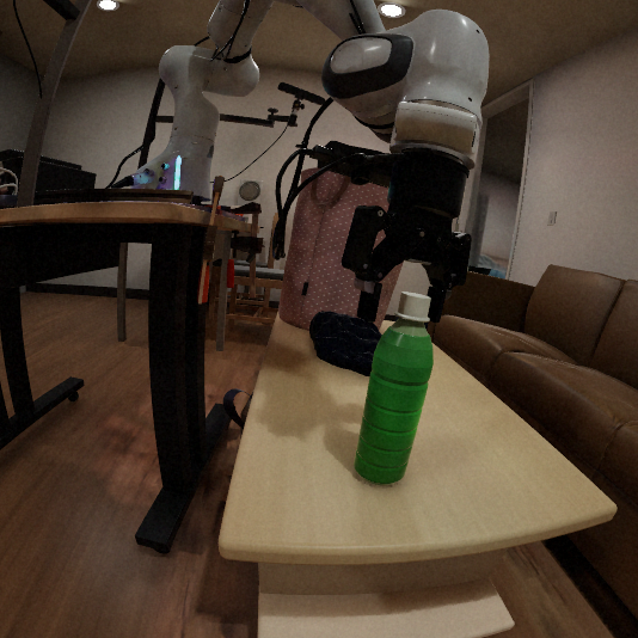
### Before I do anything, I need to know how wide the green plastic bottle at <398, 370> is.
2.4 inches

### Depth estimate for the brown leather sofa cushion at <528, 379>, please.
40.0 inches

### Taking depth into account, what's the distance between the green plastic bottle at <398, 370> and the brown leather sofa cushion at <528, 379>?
33.6 inches

